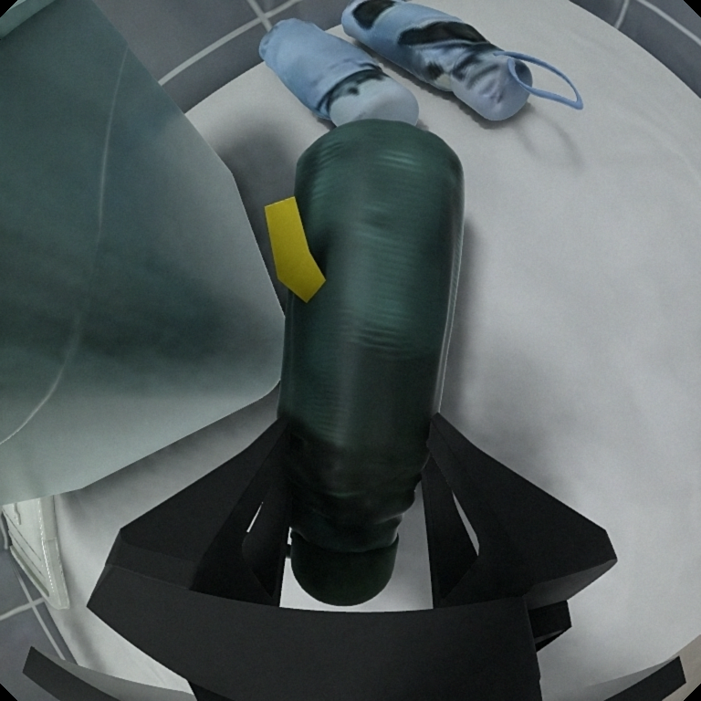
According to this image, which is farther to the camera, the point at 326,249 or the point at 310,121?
the point at 310,121

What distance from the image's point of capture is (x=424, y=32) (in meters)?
0.135

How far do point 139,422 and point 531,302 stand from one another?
0.593 feet

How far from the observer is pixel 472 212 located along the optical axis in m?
0.161

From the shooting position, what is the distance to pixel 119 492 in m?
0.202

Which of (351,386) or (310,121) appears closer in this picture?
(351,386)

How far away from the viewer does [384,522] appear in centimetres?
9.7

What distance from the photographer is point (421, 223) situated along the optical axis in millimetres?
90

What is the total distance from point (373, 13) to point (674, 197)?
0.798 feet

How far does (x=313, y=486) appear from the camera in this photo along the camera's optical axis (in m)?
0.091

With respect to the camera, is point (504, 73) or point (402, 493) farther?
point (504, 73)

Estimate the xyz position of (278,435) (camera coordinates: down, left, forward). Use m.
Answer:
(0.024, 0.020, 0.090)

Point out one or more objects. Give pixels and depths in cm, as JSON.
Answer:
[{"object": "dark green folded umbrella", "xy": [396, 273], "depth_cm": 9.0}, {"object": "white plastic box lid", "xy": [43, 562], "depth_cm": 20.6}, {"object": "light blue folded umbrella", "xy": [442, 47], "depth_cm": 13.5}]

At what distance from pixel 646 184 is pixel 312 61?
22.2 cm

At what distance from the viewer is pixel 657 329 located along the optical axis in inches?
4.91

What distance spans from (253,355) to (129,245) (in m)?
0.072

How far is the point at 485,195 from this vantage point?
6.31 inches

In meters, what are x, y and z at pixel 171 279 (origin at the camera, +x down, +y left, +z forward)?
(-0.019, 0.047, 0.078)
